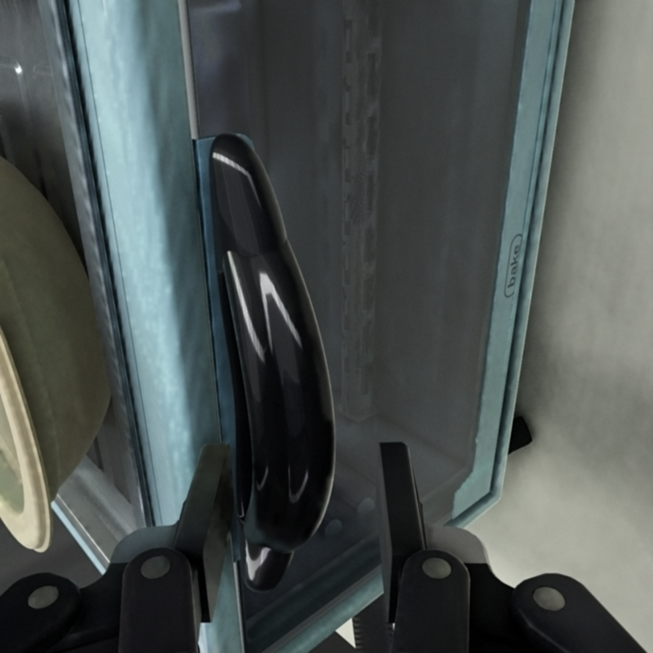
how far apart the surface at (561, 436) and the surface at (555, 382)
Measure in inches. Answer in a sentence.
Taking depth into account, the surface at (561, 436) and the surface at (555, 382) are 1.2in apart.
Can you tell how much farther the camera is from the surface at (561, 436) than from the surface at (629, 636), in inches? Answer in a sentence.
The depth of the surface at (561, 436) exceeds that of the surface at (629, 636) by 8.8in.
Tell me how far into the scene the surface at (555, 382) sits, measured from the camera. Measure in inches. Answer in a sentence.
The distance between the camera and the surface at (555, 382) comes out to 12.7in.
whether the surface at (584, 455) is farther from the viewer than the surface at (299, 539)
yes
